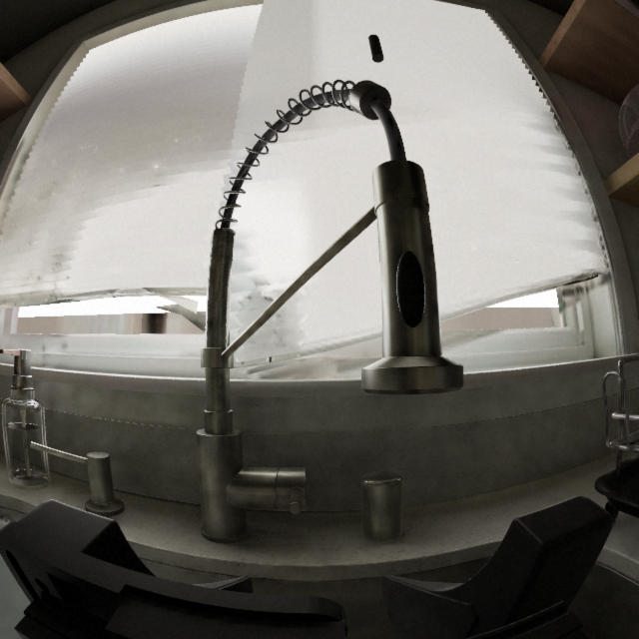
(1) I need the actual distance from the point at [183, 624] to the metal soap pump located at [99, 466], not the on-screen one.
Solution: 15 inches
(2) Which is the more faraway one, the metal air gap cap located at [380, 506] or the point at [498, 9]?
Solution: The point at [498, 9]
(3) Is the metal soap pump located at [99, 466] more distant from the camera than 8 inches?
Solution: Yes
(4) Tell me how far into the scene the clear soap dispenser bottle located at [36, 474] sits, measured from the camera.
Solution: 11 inches
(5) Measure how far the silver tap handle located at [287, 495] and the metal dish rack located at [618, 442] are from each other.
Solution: 12 inches
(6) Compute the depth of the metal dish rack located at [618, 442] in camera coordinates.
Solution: 7 inches
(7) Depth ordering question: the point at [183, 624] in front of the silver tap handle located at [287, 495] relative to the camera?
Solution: Yes
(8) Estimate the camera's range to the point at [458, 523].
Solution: 11 inches
